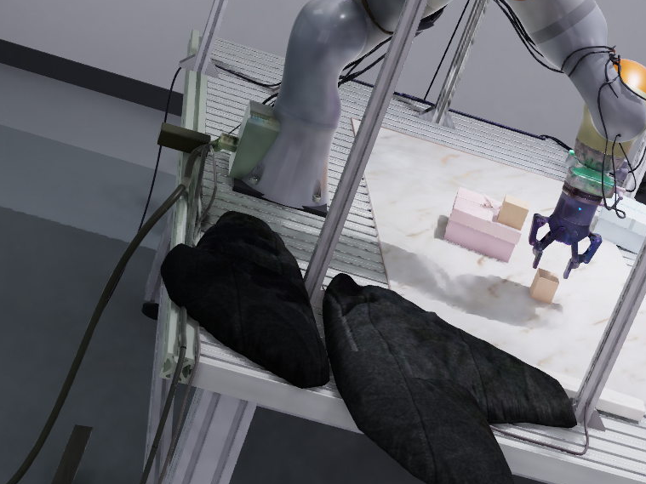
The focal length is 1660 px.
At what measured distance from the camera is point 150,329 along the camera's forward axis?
4.310 m

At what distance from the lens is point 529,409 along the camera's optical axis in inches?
107.49

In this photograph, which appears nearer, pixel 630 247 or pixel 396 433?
pixel 396 433

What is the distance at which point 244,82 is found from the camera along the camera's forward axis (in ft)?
12.952

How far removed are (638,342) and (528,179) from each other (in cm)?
82.2

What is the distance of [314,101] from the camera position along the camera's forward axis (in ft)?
10.578

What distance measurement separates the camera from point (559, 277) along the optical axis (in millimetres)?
3417

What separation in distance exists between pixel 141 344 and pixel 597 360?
5.660ft

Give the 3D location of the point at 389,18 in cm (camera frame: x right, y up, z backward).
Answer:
(12.7, 42.7, -316.6)

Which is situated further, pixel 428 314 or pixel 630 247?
pixel 630 247

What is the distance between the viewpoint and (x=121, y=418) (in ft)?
12.632

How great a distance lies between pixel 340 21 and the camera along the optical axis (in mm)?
3148

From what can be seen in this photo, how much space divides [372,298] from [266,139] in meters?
0.578

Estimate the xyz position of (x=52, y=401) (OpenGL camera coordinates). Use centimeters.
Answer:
(-62.0, -36.6, -381.5)

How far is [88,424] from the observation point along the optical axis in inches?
148.63

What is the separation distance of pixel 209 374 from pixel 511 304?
0.828 m

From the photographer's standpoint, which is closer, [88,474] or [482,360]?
[482,360]
